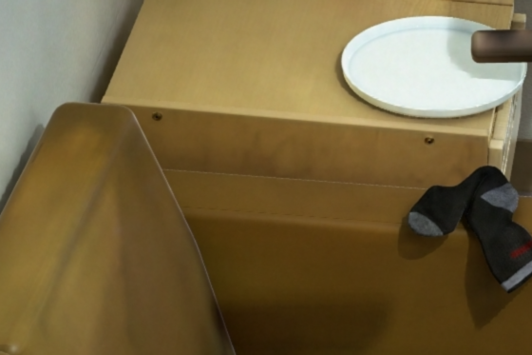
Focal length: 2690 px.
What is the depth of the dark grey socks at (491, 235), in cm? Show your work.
Real span: about 17.2 cm
Edge pixels: (441, 185), (531, 276)
Span in pixels = sqrt((531 - 441)^2 + (276 - 185)^2) = 128 px
Depth = focal length * real span / span in pixels = 2690 * 17.2 / 128 = 361.5 cm
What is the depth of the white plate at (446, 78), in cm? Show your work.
Real span: about 26.3 cm
Edge pixels: (342, 67), (527, 67)
Span in pixels = 527 - 342 = 185 px
Depth = focal length * real span / span in pixels = 2690 * 26.3 / 185 = 382.4 cm
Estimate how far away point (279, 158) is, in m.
3.755
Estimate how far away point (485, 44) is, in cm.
295.0
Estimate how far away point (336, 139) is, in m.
3.725
